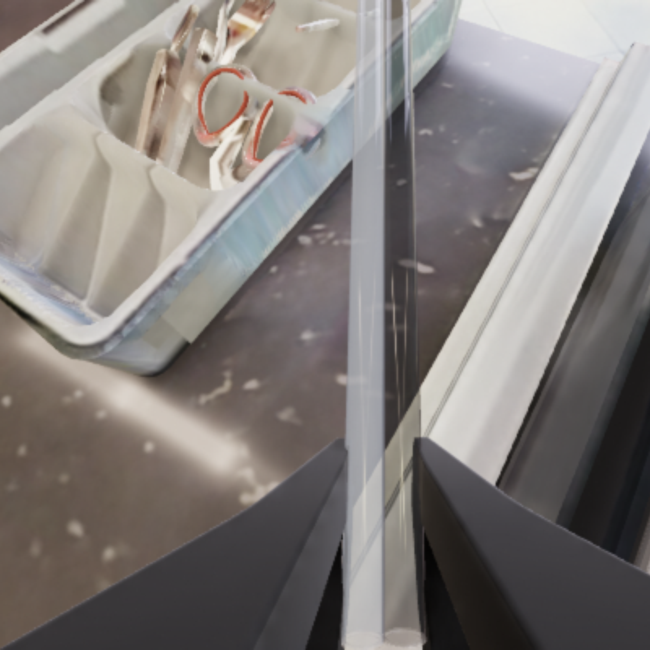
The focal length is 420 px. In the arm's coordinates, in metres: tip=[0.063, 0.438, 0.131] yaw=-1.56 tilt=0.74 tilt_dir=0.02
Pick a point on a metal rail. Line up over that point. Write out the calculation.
Metal rail: at (517, 332)
Where the gripper would land: (382, 500)
Gap right in the image ≈ 0.077 m
Gap up in the image ≈ 0.087 m
Image right, in the arm's axes = (cos(yaw), sin(yaw)) = (cos(-1.56), sin(-1.56)) = (0.011, -1.000)
Image up, in the arm's axes = (-sin(yaw), cos(yaw)) = (1.000, 0.011)
Move = gap right × image right + gap up × image up = 0.077 × (0.011, -1.000) + 0.087 × (1.000, 0.011) = (0.088, -0.076) m
Target = tip + move = (0.063, 0.438) + (0.088, -0.076) = (0.151, 0.362) m
Distance to move = √(0.088² + (-0.076)²) = 0.116 m
Lined up already (within 0.02 m)? 0.116 ≥ 0.02, so no
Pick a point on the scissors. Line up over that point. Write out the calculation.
Scissors: at (226, 151)
Where the gripper would land: (382, 500)
Gap right in the image ≈ -0.100 m
Gap up in the image ≈ 0.208 m
Image right, in the arm's axes = (cos(yaw), sin(yaw)) = (cos(-1.56), sin(-1.56)) = (0.011, -1.000)
Image up, in the arm's axes = (-sin(yaw), cos(yaw)) = (1.000, 0.011)
Move = gap right × image right + gap up × image up = -0.100 × (0.011, -1.000) + 0.208 × (1.000, 0.011) = (0.207, 0.102) m
Target = tip + move = (0.063, 0.438) + (0.207, 0.102) = (0.270, 0.540) m
Distance to move = √(0.207² + 0.102²) = 0.231 m
Lined up already (within 0.02 m)? 0.231 ≥ 0.02, so no
